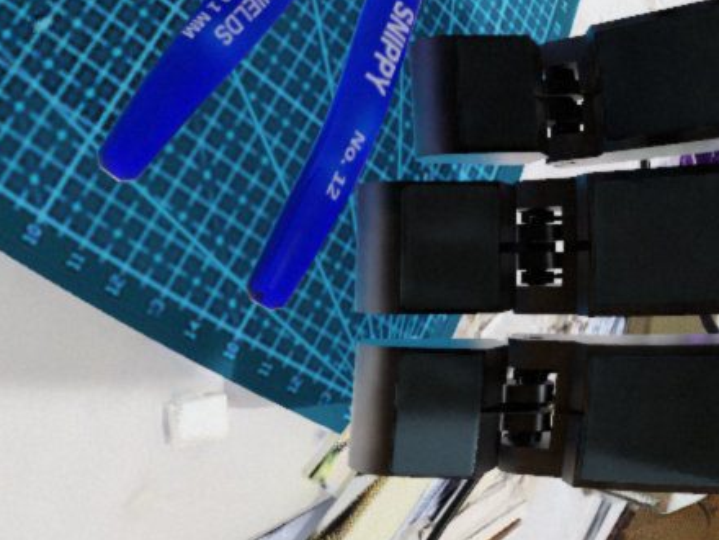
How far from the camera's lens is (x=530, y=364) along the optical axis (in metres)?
0.123

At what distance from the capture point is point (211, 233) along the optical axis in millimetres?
135

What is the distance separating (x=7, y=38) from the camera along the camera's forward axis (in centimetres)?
10.3

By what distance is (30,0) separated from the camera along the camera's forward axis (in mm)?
104

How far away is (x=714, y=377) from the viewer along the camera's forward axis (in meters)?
0.101

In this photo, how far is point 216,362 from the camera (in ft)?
0.461

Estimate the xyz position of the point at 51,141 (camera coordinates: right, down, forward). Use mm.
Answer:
(-58, -23, 112)

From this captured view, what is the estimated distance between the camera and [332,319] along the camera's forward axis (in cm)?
15.8

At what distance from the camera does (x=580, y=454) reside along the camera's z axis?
4.37 inches

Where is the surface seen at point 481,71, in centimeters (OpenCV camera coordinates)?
(2.5, -3.8, 12.4)

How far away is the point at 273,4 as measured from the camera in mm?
109

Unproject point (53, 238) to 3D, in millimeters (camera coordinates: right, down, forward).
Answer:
(-58, -5, 115)

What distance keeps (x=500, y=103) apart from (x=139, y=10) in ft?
0.246

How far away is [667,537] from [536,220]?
0.223 metres
